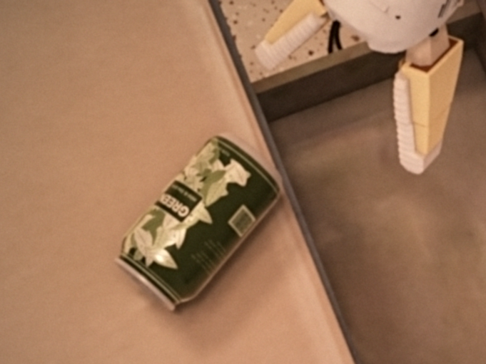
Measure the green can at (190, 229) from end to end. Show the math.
Physical size: about 12.8 cm
Opposite edges: (140, 287), (259, 152)
Apparent size = sqrt((259 - 140)^2 + (287 - 152)^2) = 180 px
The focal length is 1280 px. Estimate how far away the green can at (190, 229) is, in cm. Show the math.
Distance from the camera = focal length * physical size / apparent size = 1280 * 12.8 / 180 = 91.0 cm
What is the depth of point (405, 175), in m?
1.423
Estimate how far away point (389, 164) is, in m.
1.428
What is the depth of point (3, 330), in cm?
93.3
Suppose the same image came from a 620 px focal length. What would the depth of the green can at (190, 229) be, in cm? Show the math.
Distance from the camera = focal length * physical size / apparent size = 620 * 12.8 / 180 = 44.1 cm
